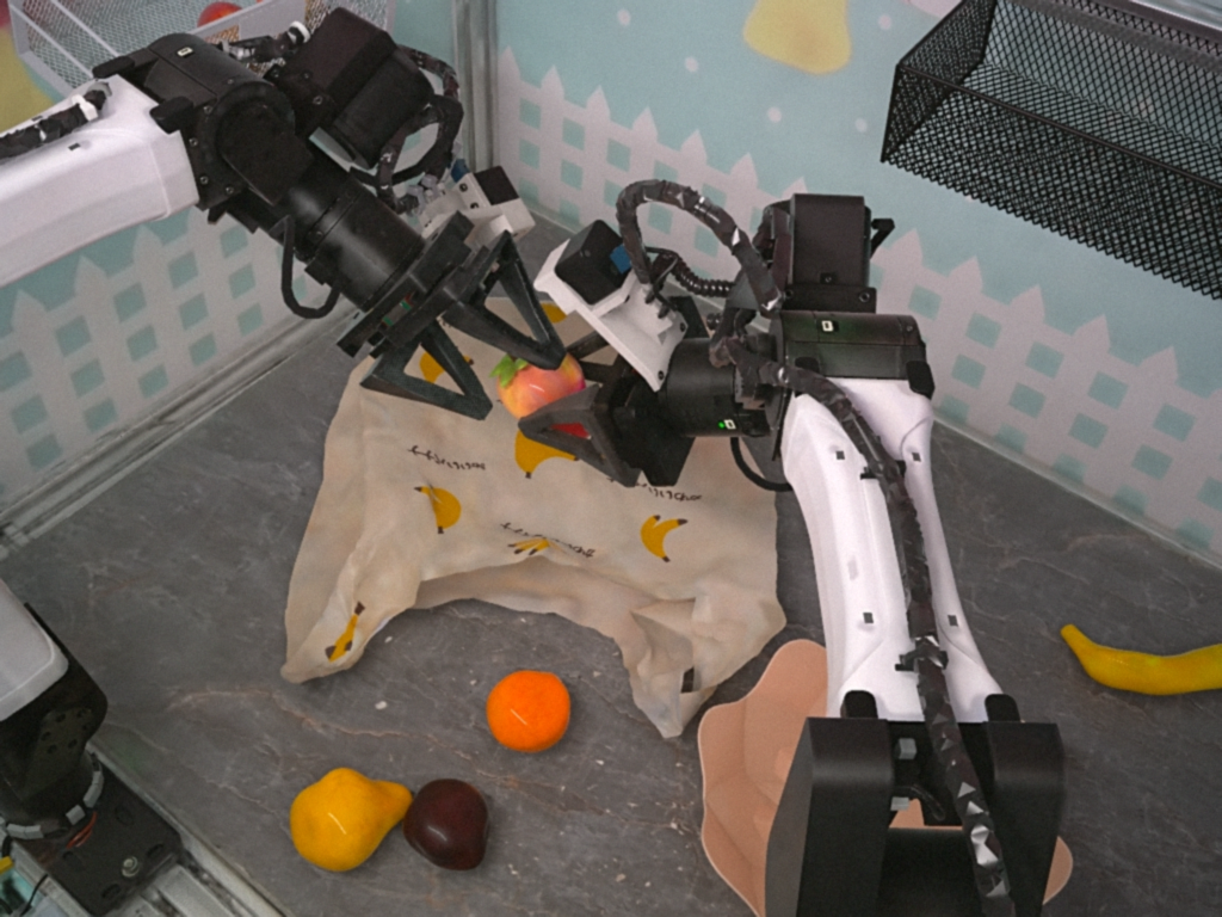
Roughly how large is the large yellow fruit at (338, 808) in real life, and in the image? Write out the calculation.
Real span ≈ 6.1 cm
Opposite edges: (311, 785), (379, 843)
Span in the image = √((379 - 311)² + (843 - 785)²) = 89 px
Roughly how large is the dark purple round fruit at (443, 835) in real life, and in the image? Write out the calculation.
Real span ≈ 5.8 cm
Opposite edges: (436, 866), (458, 779)
Span in the image = √((458 - 436)² + (866 - 779)²) = 90 px
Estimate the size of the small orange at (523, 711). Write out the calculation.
Real span ≈ 6.0 cm
Opposite edges: (486, 711), (570, 711)
Span in the image = 570 - 486 = 84 px
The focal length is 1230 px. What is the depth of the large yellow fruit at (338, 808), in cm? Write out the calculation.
Distance from the camera = focal length × real span / span in the image = 1230 × 6.1 / 89 = 84.3 cm
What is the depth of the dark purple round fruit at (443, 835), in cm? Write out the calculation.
Distance from the camera = focal length × real span / span in the image = 1230 × 5.8 / 90 = 79.3 cm
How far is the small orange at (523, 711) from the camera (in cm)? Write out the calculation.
Distance from the camera = focal length × real span / span in the image = 1230 × 6.0 / 84 = 87.9 cm
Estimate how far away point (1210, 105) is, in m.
0.860
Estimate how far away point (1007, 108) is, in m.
0.787
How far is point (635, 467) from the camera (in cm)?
71.3
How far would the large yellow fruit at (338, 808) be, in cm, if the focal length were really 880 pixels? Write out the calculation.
Distance from the camera = focal length × real span / span in the image = 880 × 6.1 / 89 = 60.3 cm
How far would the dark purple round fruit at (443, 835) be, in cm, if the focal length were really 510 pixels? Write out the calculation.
Distance from the camera = focal length × real span / span in the image = 510 × 5.8 / 90 = 32.9 cm
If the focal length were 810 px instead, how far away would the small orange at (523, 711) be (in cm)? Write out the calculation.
Distance from the camera = focal length × real span / span in the image = 810 × 6.0 / 84 = 57.9 cm
